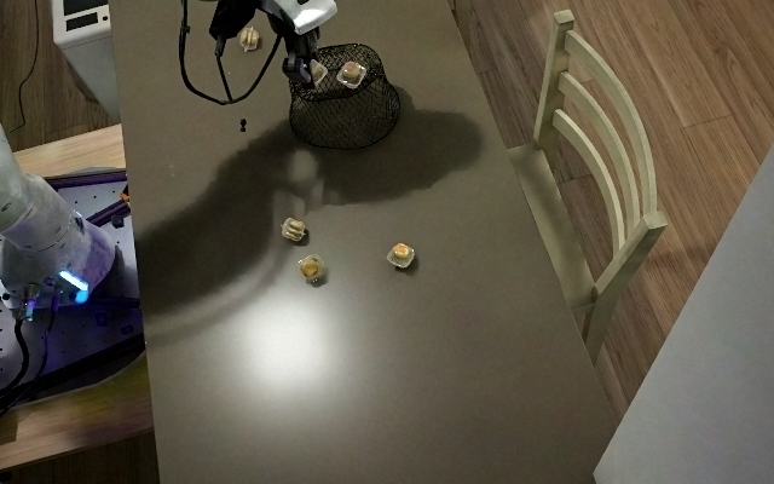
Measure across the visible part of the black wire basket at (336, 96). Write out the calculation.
Real size ~ 19.0 cm
Opposite edges: (291, 98), (397, 95)
Size in pixels = sqrt((397 - 291)**2 + (98 - 95)**2) = 106 px
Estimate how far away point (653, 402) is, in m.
0.653
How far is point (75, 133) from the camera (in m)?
2.618
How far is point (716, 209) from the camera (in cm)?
218.6
